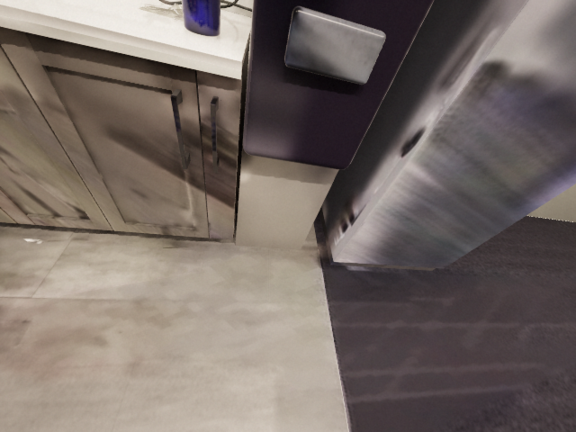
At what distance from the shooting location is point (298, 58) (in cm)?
46.7

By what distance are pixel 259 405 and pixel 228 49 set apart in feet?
3.590

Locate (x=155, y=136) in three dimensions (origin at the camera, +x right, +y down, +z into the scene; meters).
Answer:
(-0.394, -0.236, 0.648)

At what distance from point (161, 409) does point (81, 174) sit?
2.658 ft

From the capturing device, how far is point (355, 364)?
35.85 inches

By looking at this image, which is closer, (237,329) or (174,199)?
(174,199)

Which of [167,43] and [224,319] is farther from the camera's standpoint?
[224,319]

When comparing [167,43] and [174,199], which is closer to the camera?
[167,43]

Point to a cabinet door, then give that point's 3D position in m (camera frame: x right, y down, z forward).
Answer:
(221, 93), at (-0.170, -0.317, 0.562)

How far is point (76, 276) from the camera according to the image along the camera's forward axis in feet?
2.949

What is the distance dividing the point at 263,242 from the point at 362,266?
583 millimetres

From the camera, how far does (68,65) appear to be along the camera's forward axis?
500mm

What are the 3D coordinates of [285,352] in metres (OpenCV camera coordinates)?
(-0.009, 0.553, 0.885)

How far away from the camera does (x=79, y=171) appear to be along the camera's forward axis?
0.715 meters

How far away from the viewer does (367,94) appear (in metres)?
0.551

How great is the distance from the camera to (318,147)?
25.86 inches

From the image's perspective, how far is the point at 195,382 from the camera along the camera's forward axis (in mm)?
764

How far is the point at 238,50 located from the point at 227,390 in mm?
1054
